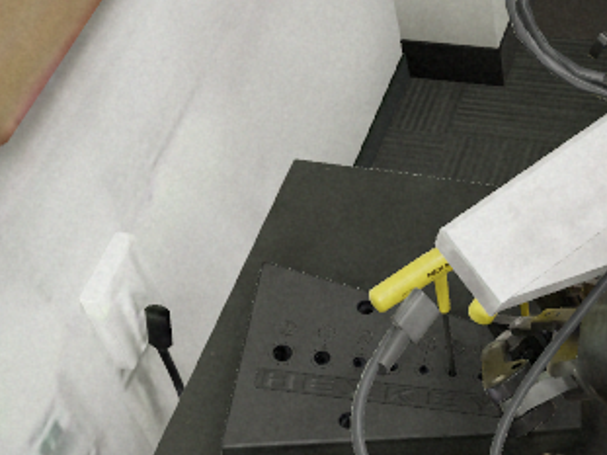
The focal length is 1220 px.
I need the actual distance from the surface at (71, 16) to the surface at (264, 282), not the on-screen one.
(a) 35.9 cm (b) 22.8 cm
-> a
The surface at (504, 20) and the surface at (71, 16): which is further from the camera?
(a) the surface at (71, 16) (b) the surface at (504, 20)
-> b
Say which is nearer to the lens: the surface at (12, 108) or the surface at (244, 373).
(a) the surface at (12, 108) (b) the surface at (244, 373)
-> b
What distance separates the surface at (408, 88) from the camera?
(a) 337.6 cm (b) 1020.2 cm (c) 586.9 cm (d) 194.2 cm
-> d
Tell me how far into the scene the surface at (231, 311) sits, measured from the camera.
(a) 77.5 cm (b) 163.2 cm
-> a
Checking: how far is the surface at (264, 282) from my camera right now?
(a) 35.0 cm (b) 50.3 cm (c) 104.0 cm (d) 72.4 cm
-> d
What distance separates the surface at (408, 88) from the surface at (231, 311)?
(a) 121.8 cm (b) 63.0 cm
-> a
